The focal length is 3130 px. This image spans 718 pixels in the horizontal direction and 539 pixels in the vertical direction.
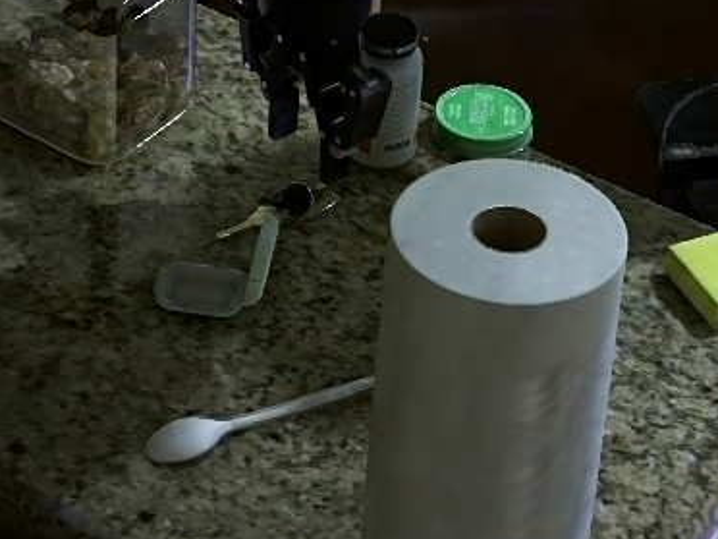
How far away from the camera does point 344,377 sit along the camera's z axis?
6.711 feet

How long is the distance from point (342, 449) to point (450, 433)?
0.848ft

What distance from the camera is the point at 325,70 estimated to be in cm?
206.5

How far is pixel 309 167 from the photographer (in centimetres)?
221.4

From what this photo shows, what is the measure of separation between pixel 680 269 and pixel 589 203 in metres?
0.389

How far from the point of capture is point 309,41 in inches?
81.37

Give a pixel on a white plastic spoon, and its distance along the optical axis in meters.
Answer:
(186, 431), 1.977 meters

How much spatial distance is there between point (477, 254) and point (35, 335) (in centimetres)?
45.2

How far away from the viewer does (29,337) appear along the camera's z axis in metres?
2.060

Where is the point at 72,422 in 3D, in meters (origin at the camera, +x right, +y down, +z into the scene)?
(-0.182, 0.097, 1.999)

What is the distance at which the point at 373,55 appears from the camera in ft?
7.092

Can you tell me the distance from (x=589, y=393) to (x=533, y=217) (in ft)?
0.339

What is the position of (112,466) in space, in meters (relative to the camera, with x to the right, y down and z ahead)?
(-0.154, 0.123, 1.970)

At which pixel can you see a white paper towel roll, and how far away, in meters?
(495,346), 1.696 meters

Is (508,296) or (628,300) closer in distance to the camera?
(508,296)

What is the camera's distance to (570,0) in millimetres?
3239

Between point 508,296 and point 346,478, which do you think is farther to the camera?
point 346,478

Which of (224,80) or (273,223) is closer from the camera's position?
(273,223)

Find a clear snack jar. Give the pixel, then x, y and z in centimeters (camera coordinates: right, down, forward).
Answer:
(58, 70), at (-20.6, -13.7, 215.9)

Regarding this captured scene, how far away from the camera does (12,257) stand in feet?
6.957
